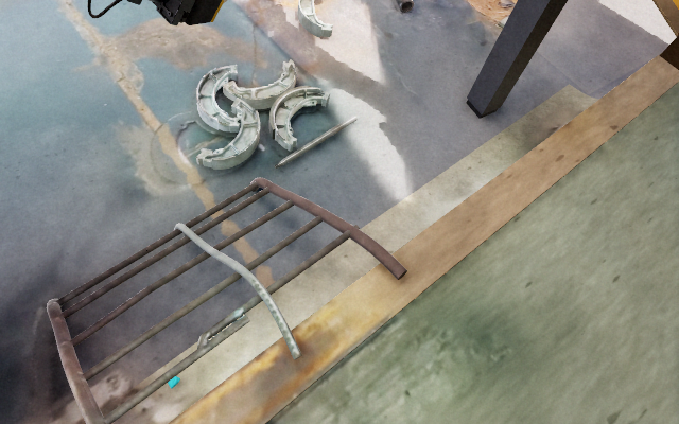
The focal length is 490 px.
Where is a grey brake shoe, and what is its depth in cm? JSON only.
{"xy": [311, 24], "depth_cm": 84.0}
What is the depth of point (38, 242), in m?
0.61
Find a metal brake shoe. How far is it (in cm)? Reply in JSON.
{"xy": [247, 133], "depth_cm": 71.4}
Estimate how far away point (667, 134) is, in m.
0.63
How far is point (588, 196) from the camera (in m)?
0.56
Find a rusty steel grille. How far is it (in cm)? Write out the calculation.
Location: (76, 374)
Endpoints: (71, 388), (351, 224)
Size in pixels = sqrt((351 - 71)^2 + (388 - 224)^2) = 324 px
True size ≈ 29.3 cm
Distance = focal length * true size / size in pixels = 490 * 29.3 / 324 = 44.3 cm
